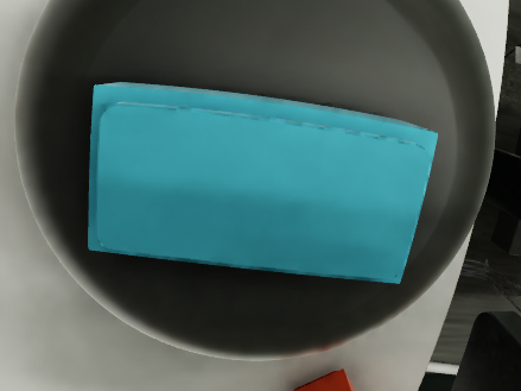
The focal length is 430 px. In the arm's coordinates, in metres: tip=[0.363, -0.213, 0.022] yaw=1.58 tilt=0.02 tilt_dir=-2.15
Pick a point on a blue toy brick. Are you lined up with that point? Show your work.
Blue toy brick: at (188, 159)
Going straight down, the gripper lands at: (221, 262)
Offset right in the image ≈ -0.005 m
Offset up in the image ≈ 0.030 m
Image right, in the arm's axes = (cos(yaw), sin(yaw)) = (cos(1.58), sin(1.58)) = (-0.009, 1.000)
Image up, in the arm's axes = (-sin(yaw), cos(yaw)) = (-1.000, -0.009)
Move = offset right × image right + offset up × image up = -0.005 × (-0.009, 1.000) + 0.030 × (-1.000, -0.009) = (-0.030, -0.005) m
New position = tip + move = (0.363, -0.213) + (-0.030, -0.005) = (0.333, -0.218) m
Distance to move = √((-0.030)² + (-0.005)²) = 0.030 m
Lined up (within 0.02 m)? 0.030 ≥ 0.02, so no
